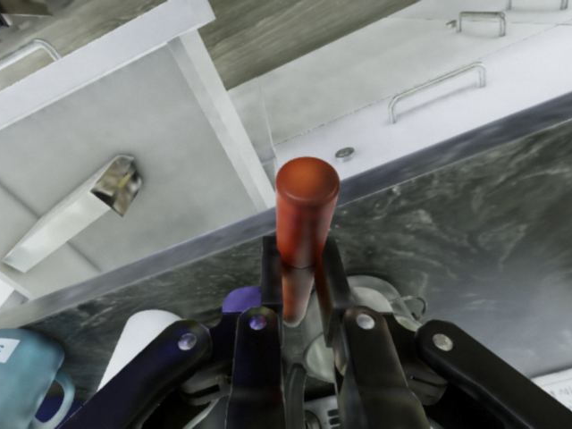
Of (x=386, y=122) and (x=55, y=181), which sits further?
(x=55, y=181)

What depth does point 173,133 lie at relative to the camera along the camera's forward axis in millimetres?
367

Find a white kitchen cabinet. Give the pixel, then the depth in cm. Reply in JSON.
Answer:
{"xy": [368, 80], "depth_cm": 48.7}

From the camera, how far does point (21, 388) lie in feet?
0.85

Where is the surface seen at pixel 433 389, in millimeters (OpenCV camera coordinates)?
(39, 46, 78)

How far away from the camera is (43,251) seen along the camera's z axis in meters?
0.33

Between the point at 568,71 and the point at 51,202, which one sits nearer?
the point at 568,71

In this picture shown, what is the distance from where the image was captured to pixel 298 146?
0.39 metres

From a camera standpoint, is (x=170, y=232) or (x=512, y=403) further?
(x=170, y=232)

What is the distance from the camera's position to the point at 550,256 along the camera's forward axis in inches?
12.65

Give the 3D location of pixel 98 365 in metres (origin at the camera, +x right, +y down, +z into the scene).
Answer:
(-0.233, 0.188, 0.345)

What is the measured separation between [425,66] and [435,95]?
115mm

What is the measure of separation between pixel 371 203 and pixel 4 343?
1.241ft

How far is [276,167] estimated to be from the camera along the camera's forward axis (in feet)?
1.35

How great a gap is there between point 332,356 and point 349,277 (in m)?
0.11

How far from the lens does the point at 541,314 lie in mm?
388

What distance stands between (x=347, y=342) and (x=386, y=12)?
111.0 centimetres

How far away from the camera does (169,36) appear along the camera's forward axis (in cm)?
19.8
